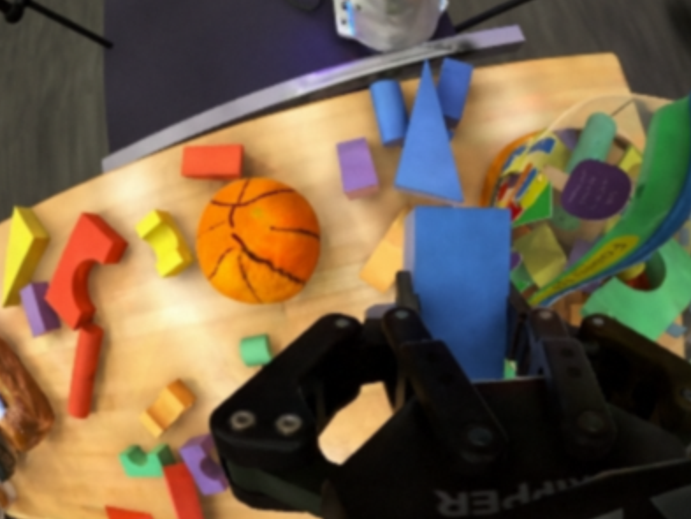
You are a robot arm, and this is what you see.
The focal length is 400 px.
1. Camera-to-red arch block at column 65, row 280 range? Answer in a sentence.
From where the picture was taken, the red arch block at column 65, row 280 is about 466 millimetres away.
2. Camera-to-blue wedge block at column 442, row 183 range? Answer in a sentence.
From where the picture was taken, the blue wedge block at column 442, row 183 is about 384 millimetres away.
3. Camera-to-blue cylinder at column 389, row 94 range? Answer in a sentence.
From where the picture was taken, the blue cylinder at column 389, row 94 is about 424 millimetres away.
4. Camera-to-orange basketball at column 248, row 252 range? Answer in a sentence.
From where the picture was taken, the orange basketball at column 248, row 252 is about 367 millimetres away.
